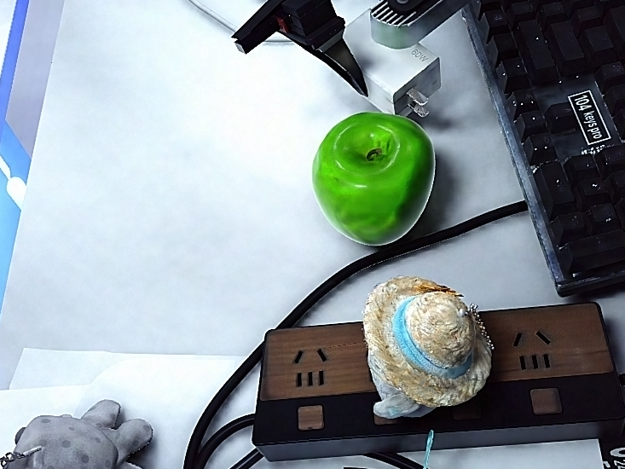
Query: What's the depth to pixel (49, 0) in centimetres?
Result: 192.2
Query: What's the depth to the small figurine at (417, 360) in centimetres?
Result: 46.7
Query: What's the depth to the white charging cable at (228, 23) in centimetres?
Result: 73.1
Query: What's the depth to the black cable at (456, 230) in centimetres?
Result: 59.4
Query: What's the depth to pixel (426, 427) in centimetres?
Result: 50.1
